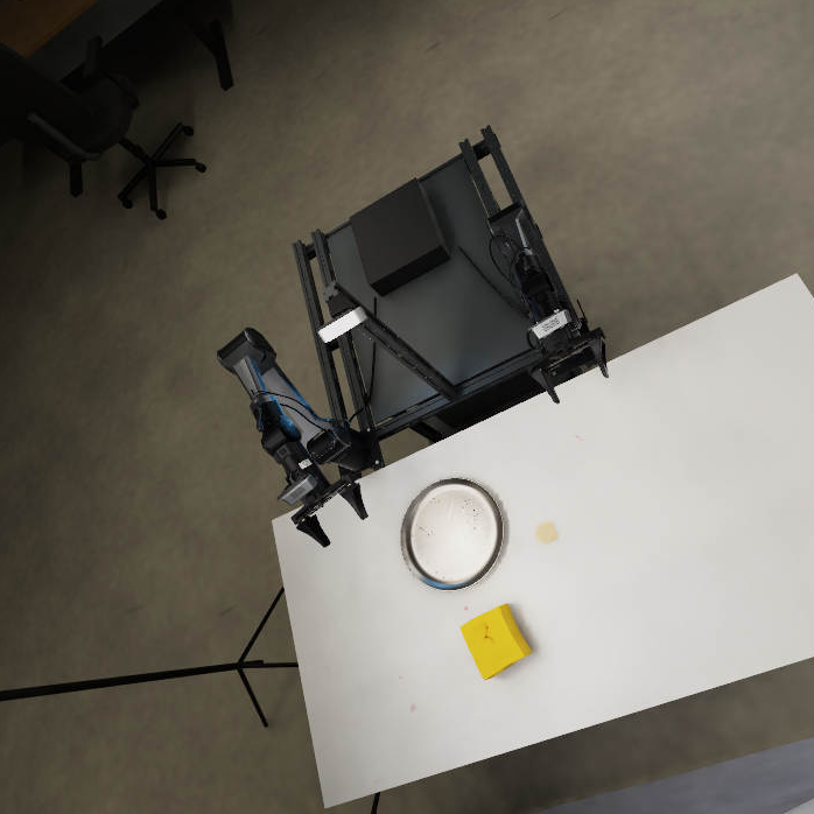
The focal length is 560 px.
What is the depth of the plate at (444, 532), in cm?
130.2
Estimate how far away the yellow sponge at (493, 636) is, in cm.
109.2
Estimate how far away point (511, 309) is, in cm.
143.7
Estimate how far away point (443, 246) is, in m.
1.516
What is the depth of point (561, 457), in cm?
127.2
